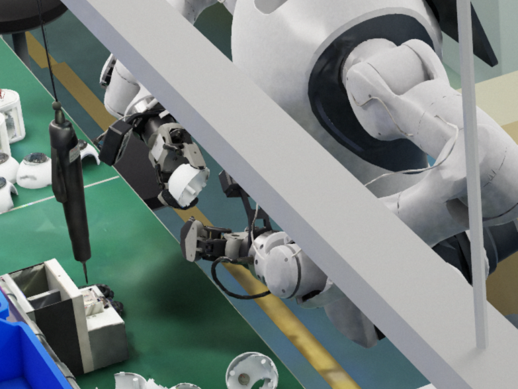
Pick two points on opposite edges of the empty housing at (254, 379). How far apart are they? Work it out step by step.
True size ≈ 7.3 cm
Edges: (228, 379), (277, 379)
Apparent size = 277 − 228 = 49 px
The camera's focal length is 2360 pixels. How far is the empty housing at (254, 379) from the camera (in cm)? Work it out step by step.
Distance from the camera = focal length × true size / apparent size = 2360 × 7.3 / 49 = 351.6 cm
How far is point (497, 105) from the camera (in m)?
5.196
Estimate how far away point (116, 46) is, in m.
2.450
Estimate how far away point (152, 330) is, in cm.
362.6
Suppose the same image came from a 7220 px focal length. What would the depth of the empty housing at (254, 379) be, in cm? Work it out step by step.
Distance from the camera = focal length × true size / apparent size = 7220 × 7.3 / 49 = 1075.6 cm
